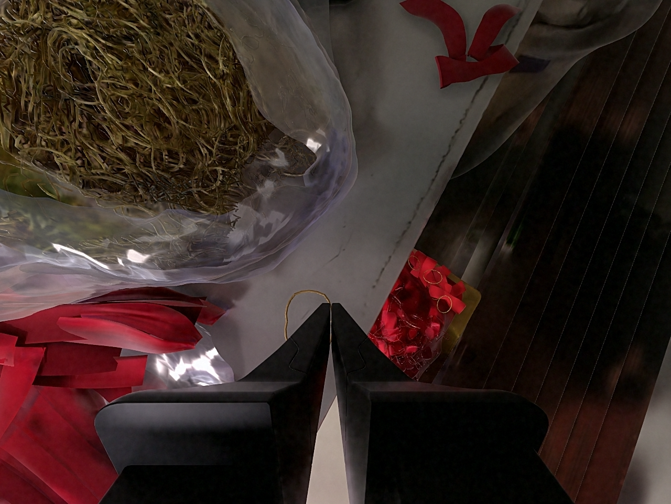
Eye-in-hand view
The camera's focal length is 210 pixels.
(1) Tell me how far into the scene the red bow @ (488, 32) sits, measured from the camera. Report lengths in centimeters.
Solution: About 15.2 centimeters.
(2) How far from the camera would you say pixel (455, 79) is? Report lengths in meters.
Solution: About 0.149 meters.
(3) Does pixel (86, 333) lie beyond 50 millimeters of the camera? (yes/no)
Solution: Yes.
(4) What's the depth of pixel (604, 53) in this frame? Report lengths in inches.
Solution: About 17.9 inches.
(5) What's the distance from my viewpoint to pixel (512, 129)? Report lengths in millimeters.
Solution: About 531 millimeters.
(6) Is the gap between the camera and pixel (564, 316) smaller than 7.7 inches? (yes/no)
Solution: No.
